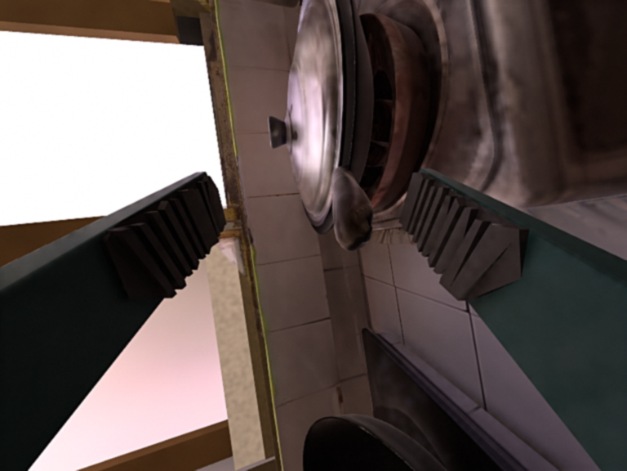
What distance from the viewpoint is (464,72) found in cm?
13.5

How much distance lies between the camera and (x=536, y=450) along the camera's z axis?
193 mm

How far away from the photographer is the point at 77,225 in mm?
438

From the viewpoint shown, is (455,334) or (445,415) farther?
(455,334)

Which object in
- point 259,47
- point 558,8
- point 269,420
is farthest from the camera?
point 269,420

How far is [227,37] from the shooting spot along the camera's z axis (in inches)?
15.85

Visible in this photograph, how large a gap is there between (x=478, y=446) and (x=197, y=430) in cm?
64.3

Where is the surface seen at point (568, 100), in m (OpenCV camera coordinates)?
(0.140, -0.073, 0.099)

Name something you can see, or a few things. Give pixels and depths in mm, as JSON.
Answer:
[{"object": "steel domed lid", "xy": [317, 38], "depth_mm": 172}]

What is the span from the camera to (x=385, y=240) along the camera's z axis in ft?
1.31

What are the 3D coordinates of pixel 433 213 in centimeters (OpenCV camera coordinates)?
(3.9, -0.7, 5.9)

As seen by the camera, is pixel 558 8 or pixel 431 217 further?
pixel 558 8

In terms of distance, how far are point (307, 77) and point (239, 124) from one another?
0.886 feet

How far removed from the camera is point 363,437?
297 millimetres

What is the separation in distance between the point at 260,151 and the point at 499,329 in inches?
17.84

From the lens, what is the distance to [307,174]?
0.793 ft

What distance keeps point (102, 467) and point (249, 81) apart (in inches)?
38.09

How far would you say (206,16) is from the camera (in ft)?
1.74
